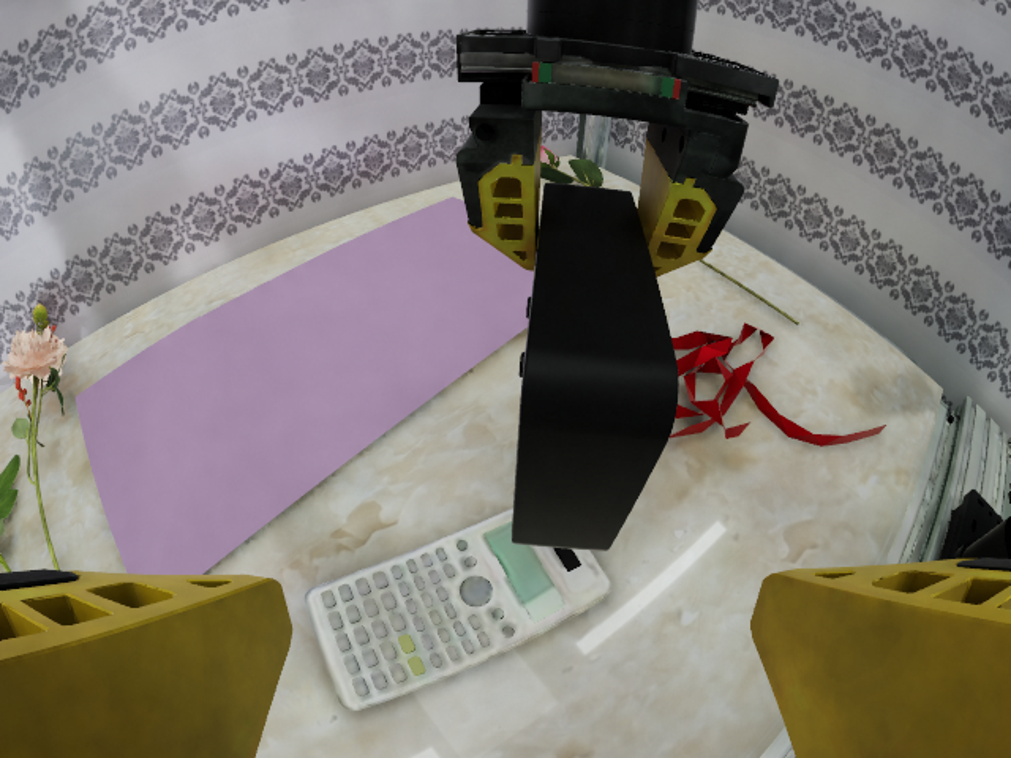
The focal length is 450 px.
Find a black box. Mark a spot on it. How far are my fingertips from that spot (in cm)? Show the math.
Where the fingertips would meet: at (528, 625), depth ≈ 6.7 cm
Black box: at (624, 363), depth ≈ 11.4 cm
Forward = object depth − fingertip depth = 11.4 − 6.7 = 4.7 cm
Right of the fingertips ≈ 2.7 cm
Down from the fingertips ≈ -4.5 cm
Distance = √(forward² + right² + down²) = √(4.7² + 2.7² + (-4.5)²) = 7.0 cm
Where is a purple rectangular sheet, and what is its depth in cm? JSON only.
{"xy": [266, 419], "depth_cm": 32.6}
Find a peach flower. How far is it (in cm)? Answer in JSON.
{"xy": [30, 362], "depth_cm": 26.4}
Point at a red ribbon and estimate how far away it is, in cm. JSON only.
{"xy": [711, 351], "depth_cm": 37.9}
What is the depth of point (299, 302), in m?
0.423
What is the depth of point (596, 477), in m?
0.132
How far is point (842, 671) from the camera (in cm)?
4.1
